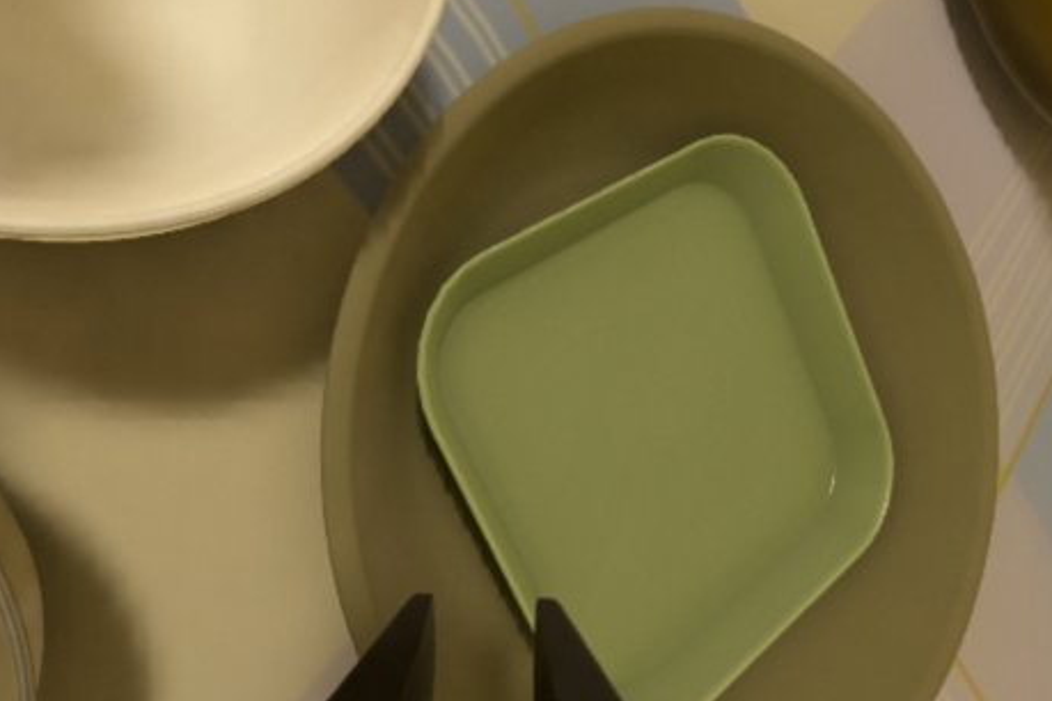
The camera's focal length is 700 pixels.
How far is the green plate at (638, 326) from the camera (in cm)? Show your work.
Actual size ~ 13.5 cm
Edge pixels: (564, 210), (780, 634)
Size in the image = sqrt((780 - 564)**2 + (634 - 210)**2) = 476 px
Depth = focal length * actual size / size in the image = 700 * 13.5 / 476 = 19.9 cm
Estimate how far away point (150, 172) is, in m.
0.129
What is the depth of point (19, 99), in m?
0.129
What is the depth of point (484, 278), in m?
0.167
